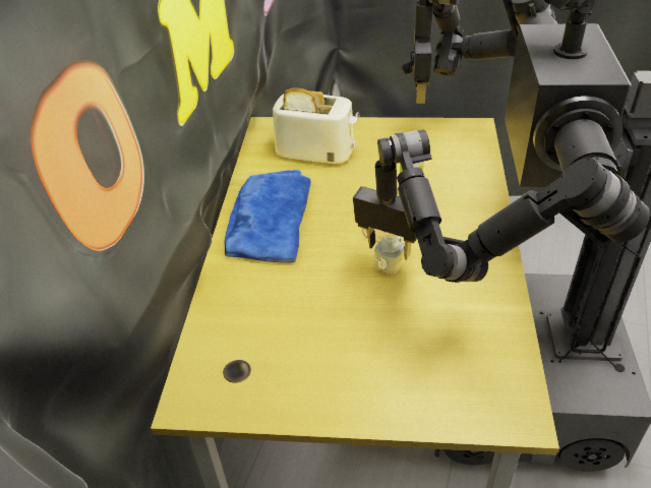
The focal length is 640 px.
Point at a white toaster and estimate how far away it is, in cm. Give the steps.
Location: (337, 134)
Edges: (273, 129), (352, 129)
Size in pixels = 352 - 273 = 79 px
Actual size ≈ 23.7 cm
Depth = focal length × actual size / size in pixels = 640 × 23.7 / 79 = 192.0 cm
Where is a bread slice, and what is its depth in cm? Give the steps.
Location: (308, 101)
Edges: (282, 98), (315, 101)
Size in pixels = √((315 - 282)² + (101 - 98)²) = 33 px
Actual size ≈ 9.8 cm
Depth = focal length × actual size / size in pixels = 640 × 9.8 / 33 = 190.1 cm
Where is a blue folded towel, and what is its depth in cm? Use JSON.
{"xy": [257, 203], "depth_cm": 175.9}
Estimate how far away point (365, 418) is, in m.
1.283
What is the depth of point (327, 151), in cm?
190.8
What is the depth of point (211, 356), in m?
1.418
